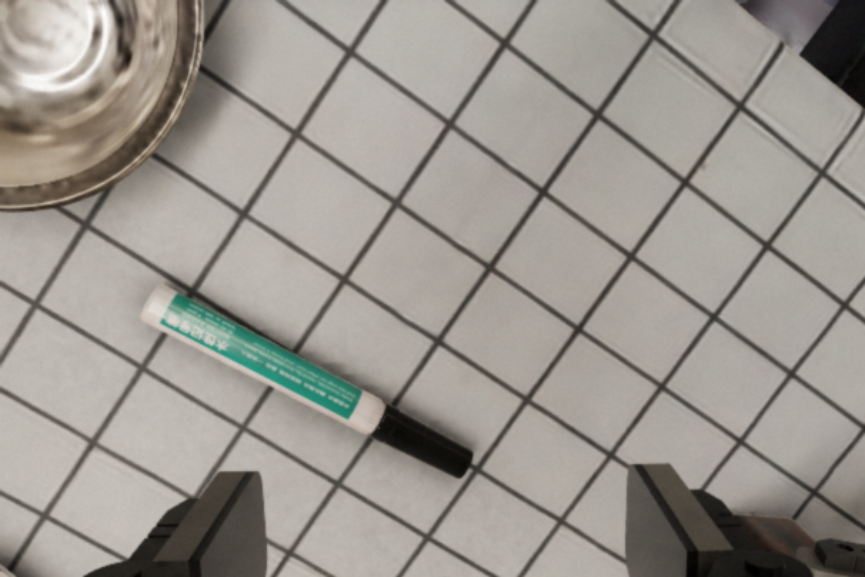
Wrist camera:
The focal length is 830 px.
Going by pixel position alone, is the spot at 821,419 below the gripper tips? no
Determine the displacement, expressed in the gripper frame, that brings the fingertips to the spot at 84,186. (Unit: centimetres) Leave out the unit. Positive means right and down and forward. -12.3, -5.5, 14.7
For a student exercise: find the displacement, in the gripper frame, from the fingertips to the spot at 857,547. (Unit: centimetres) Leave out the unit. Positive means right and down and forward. 16.3, 8.7, 16.0
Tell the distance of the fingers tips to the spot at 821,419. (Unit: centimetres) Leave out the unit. 28.9
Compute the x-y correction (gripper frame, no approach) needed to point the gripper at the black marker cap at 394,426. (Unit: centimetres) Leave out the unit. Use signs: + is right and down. -2.2, 4.5
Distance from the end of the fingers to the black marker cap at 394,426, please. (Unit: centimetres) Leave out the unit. 19.5
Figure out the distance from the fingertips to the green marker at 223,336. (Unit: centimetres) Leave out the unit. 20.1
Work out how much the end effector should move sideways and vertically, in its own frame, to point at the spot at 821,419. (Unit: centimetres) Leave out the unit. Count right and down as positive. 17.4, 5.4
